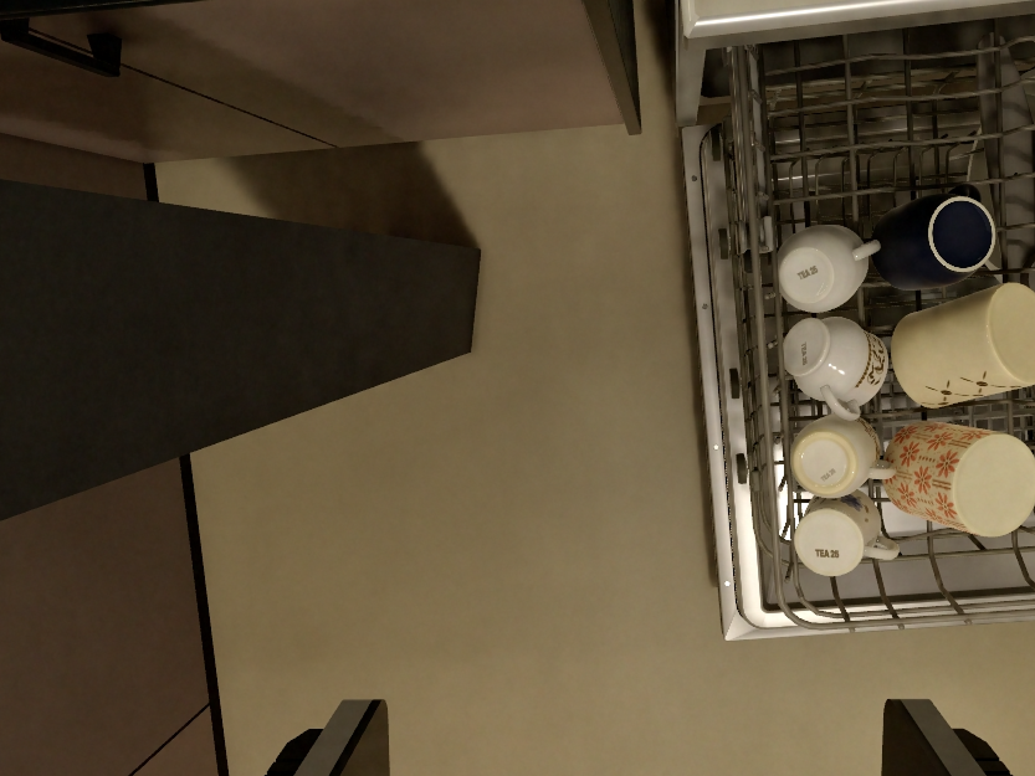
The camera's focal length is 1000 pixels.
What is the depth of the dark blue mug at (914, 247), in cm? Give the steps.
Actual span: about 9.6 cm
Endpoints: (872, 262), (992, 222)
Apparent span = sqrt((992 - 872)^2 + (262 - 222)^2) = 126 px
Distance = focal length * actual span / apparent span = 1000 * 9.6 / 126 = 76.2 cm
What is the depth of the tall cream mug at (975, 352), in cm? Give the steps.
Actual span: about 7.6 cm
Endpoints: (958, 299), (989, 394)
Apparent span = sqrt((989 - 958)^2 + (394 - 299)^2) = 100 px
Distance = focal length * actual span / apparent span = 1000 * 7.6 / 100 = 76.0 cm
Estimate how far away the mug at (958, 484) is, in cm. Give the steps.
Actual span: about 7.8 cm
Endpoints: (948, 526), (973, 427)
Apparent span = sqrt((973 - 948)^2 + (526 - 427)^2) = 102 px
Distance = focal length * actual span / apparent span = 1000 * 7.8 / 102 = 76.5 cm
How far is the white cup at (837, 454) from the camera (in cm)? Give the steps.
Actual span: about 6.3 cm
Endpoints: (823, 417), (852, 491)
Apparent span = sqrt((852 - 823)^2 + (491 - 417)^2) = 79 px
Distance = focal length * actual span / apparent span = 1000 * 6.3 / 79 = 79.7 cm
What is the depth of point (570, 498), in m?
1.383
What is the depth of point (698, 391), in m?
1.354
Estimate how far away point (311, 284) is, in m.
0.737
